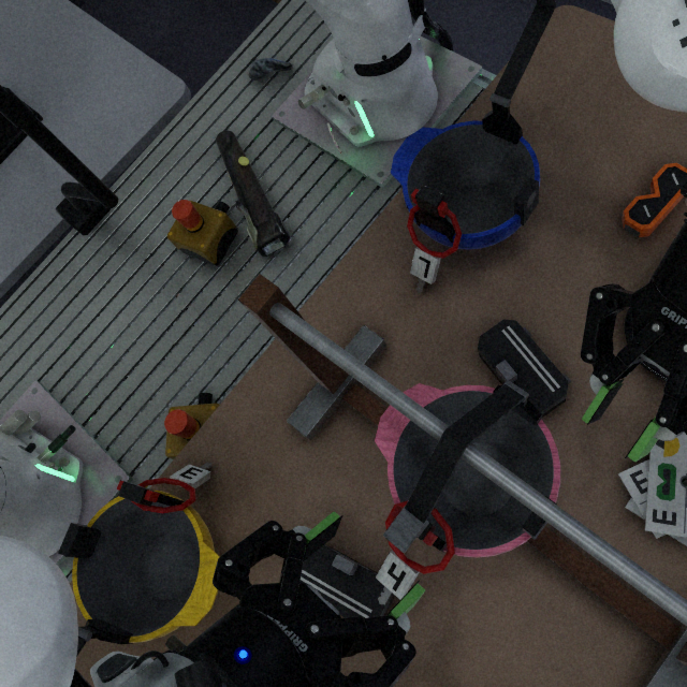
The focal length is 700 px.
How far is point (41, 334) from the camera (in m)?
1.15
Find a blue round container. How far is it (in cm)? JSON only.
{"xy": [505, 165], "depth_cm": 86.9}
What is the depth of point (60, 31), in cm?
139.6
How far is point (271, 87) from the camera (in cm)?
120.6
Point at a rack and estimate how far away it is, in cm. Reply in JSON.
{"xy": [664, 670], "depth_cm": 65.8}
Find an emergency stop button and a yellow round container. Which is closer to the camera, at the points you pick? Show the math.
Emergency stop button: at (199, 224), depth ≈ 106.2 cm
Yellow round container: at (140, 601), depth ≈ 80.9 cm
Depths: 80.9 < 106.2
Closer to the camera: yellow round container
